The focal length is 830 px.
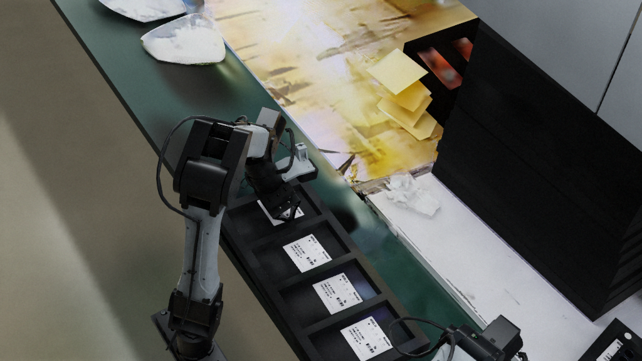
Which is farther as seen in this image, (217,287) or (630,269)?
(630,269)

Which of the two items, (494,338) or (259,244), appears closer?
(494,338)

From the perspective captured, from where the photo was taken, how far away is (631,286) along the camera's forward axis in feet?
5.352

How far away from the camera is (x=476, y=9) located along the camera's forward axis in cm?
136.8

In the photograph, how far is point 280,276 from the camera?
65.30 inches

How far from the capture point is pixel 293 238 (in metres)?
1.726

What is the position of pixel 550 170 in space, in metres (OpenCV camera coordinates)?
(0.436, -0.018, 1.575)

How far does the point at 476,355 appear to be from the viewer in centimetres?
109.2

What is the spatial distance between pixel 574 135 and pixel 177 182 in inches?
28.32

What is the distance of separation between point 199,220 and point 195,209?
0.070ft

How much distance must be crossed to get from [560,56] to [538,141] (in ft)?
1.170

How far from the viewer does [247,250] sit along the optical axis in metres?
1.669

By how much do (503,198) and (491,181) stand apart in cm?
4.3

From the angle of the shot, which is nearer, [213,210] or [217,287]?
[213,210]

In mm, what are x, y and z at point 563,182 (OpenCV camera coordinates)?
(456, 4, 1558)

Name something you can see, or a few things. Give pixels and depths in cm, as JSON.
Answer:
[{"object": "crumpled white tissue", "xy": [408, 187], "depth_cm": 181.1}, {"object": "white label card", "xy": [362, 331], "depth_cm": 158.0}]

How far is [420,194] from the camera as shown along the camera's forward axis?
1.796 meters

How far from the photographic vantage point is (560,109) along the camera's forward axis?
4.932 ft
